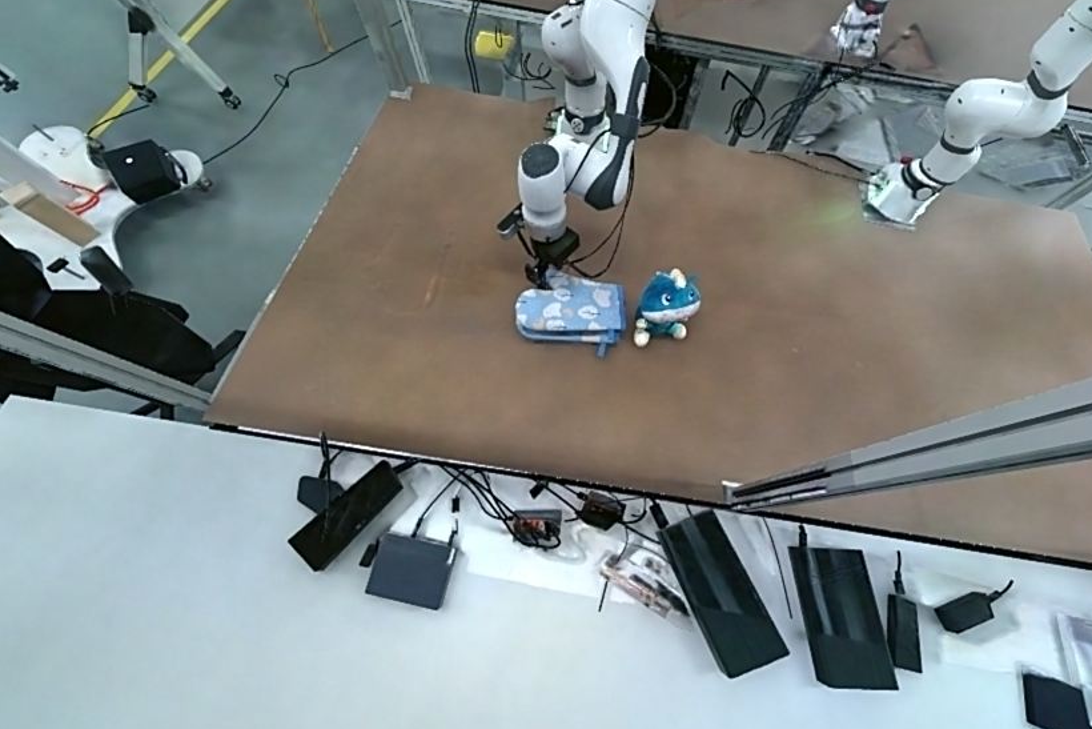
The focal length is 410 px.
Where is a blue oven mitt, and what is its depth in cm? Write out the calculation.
Position in the image: (537, 309)
Endpoints: (519, 296), (624, 309)
Size in pixels = √((624 − 519)² + (309 − 296)²) = 106 px
True size ≈ 26.2 cm
Depth = focal length × true size / size in pixels = 410 × 26.2 / 106 = 101.3 cm
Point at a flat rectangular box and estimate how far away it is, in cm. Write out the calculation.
Position in the image: (425, 561)
Endpoints: (374, 561), (449, 580)
Size in pixels = √((449 − 374)² + (580 − 561)²) = 77 px
True size ≈ 15.2 cm
Depth = focal length × true size / size in pixels = 410 × 15.2 / 77 = 80.9 cm
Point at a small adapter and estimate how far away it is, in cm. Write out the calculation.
Position in the image: (971, 607)
Endpoints: (940, 623), (989, 602)
Size in pixels = √((989 − 940)² + (623 − 602)²) = 53 px
True size ≈ 11.3 cm
Depth = focal length × true size / size in pixels = 410 × 11.3 / 53 = 87.4 cm
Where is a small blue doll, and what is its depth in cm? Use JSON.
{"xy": [677, 299], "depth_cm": 91.2}
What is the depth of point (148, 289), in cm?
179.5
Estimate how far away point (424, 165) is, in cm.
123.4
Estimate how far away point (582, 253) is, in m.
1.152
